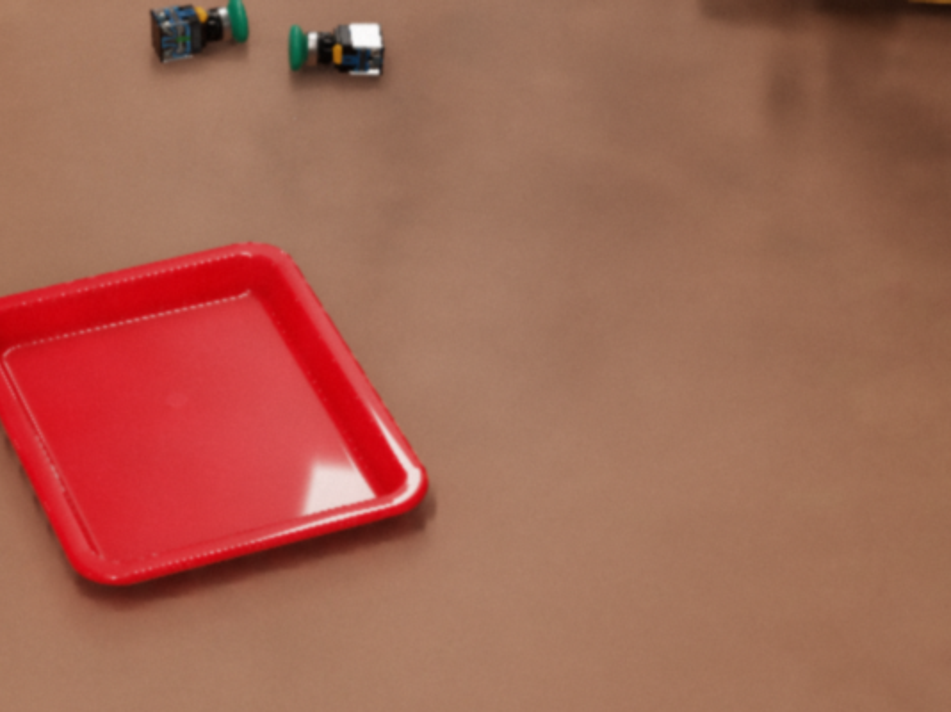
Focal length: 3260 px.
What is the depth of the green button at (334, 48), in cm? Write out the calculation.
Physical size: about 8.0 cm
Edges: (288, 48), (384, 48)
Size in the image = 384 - 288 = 96 px
Depth = focal length * physical size / size in the image = 3260 * 8.0 / 96 = 271.7 cm
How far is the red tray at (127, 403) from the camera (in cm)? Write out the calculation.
Physical size: about 26.2 cm
Edges: (16, 453), (359, 364)
Size in the image = sqrt((359 - 16)^2 + (453 - 364)^2) = 354 px
Depth = focal length * physical size / size in the image = 3260 * 26.2 / 354 = 241.3 cm
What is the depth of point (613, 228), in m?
2.57
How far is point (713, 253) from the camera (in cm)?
255.1
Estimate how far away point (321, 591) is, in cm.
224.8
